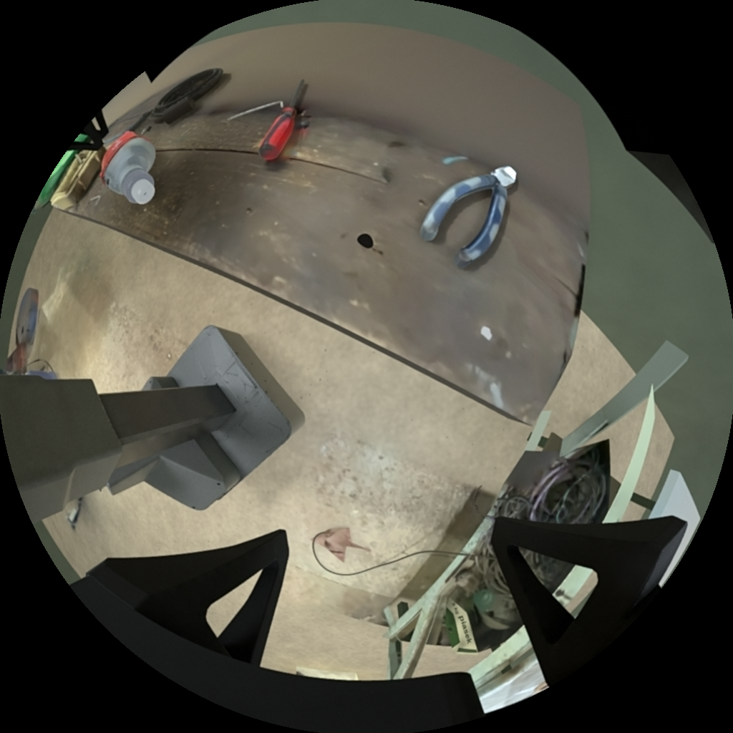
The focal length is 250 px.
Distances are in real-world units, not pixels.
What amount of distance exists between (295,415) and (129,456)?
0.58 meters

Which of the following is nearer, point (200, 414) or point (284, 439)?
point (200, 414)

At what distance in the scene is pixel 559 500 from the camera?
58.3cm

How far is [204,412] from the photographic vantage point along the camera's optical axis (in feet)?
1.98

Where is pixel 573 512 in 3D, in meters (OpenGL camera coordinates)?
(0.705, -0.498, -0.559)

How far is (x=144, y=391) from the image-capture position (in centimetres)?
43.0

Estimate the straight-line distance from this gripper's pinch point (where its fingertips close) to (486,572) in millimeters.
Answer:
1007

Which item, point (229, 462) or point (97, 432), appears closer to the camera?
point (97, 432)

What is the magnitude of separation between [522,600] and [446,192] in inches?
10.57

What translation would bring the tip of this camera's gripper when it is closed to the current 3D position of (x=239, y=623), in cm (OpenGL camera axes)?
(-5.4, -1.3, 4.1)

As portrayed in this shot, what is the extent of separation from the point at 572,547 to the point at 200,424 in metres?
0.75

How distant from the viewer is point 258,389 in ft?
2.54

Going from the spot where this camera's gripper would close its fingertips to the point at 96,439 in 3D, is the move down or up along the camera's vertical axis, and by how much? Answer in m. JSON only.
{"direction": "down", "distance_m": 0.045}

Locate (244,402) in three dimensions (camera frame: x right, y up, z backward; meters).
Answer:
(-0.406, -0.120, -0.776)

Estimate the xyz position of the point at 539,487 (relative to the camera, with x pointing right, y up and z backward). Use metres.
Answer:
(0.557, -0.388, -0.624)

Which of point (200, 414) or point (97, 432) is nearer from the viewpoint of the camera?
point (97, 432)

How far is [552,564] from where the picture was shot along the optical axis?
0.56 metres

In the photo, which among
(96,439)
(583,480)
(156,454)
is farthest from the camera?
(583,480)

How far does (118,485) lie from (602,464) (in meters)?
1.52

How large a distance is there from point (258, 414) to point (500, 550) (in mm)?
813

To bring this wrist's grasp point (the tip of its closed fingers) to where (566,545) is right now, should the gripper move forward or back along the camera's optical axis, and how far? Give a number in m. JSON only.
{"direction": "back", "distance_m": 0.043}

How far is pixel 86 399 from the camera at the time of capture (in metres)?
0.25

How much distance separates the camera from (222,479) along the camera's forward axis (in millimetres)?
660

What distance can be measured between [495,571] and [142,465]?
1.22 m

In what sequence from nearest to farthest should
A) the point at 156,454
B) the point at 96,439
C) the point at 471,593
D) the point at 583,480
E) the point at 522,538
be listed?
the point at 522,538, the point at 96,439, the point at 156,454, the point at 583,480, the point at 471,593

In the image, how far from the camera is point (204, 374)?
77.7 cm

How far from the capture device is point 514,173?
18.4cm
